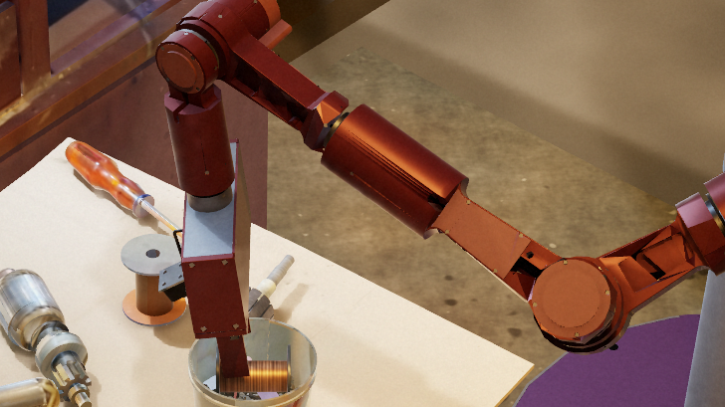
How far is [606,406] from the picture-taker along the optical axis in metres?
3.127

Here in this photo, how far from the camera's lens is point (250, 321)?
99.73 inches

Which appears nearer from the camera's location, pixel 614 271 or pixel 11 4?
pixel 614 271

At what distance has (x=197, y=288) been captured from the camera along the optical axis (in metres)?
2.334

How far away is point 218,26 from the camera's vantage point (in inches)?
90.07

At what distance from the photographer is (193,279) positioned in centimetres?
232.8

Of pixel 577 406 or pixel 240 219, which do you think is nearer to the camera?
pixel 240 219

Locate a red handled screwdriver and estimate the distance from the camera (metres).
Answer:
[78, 157], 2.807 metres

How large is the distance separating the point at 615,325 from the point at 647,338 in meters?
0.961

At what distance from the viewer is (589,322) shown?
2.220m

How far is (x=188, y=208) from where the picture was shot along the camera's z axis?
237.2 centimetres

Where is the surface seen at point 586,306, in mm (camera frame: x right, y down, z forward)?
(172, 80, 2220)

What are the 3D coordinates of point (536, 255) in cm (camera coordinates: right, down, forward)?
(13.5, 4.0, 223.5)

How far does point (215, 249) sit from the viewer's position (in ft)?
7.631

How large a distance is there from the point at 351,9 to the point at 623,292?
78.63 inches

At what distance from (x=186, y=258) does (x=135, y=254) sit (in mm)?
319

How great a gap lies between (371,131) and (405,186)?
2.05 inches
